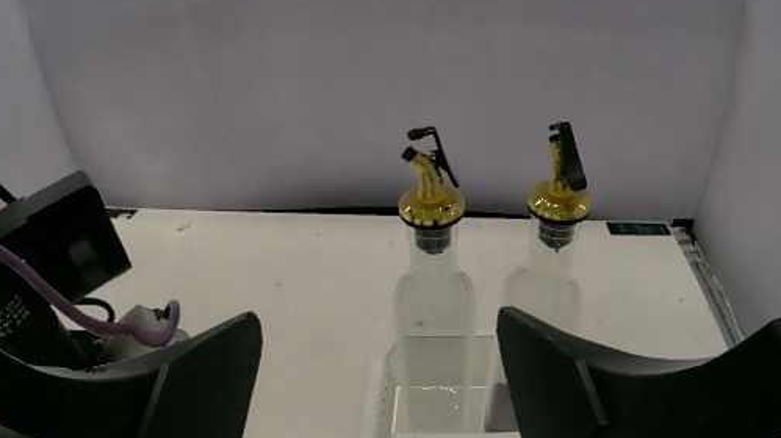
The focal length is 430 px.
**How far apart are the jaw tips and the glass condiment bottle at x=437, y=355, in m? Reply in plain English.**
Distance is 0.150 metres.

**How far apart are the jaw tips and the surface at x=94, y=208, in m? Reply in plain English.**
Distance is 0.188 metres.

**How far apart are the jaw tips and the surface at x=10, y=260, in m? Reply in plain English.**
Distance is 0.167 metres.

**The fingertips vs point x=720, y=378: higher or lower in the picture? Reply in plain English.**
In the picture, the fingertips appear higher than point x=720, y=378.

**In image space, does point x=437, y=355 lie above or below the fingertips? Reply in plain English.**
Point x=437, y=355 appears below the fingertips in the picture.

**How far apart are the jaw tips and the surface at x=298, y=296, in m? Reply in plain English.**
Distance is 0.441 metres.

